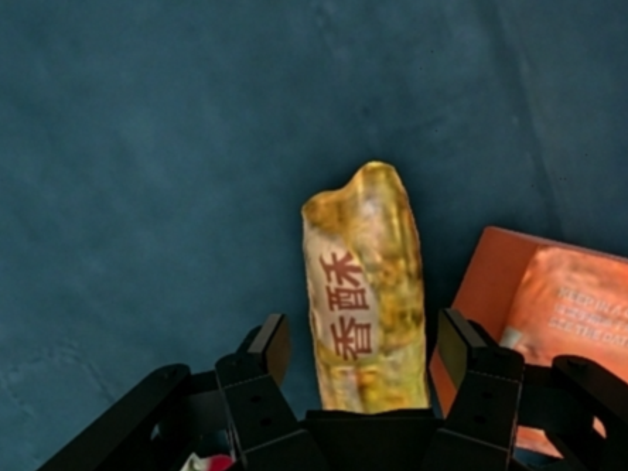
[INFO] spatial distance the surface at (393, 79) to the yellow gold snack pack at (369, 310): 10.7 cm.
[INFO] spatial distance the surface at (358, 44) to the surface at (286, 180): 6.9 cm.
[INFO] spatial distance the surface at (24, 461) to the surface at (171, 219): 20.0 cm.
[INFO] spatial distance the surface at (623, 20) to the surface at (617, 54): 1.3 cm.
[INFO] the yellow gold snack pack at (369, 310) distance from viewpoint: 15.0 cm.
[INFO] distance camera to the surface at (286, 180): 18.0 cm.
[INFO] depth of the surface at (393, 79): 16.8 cm.
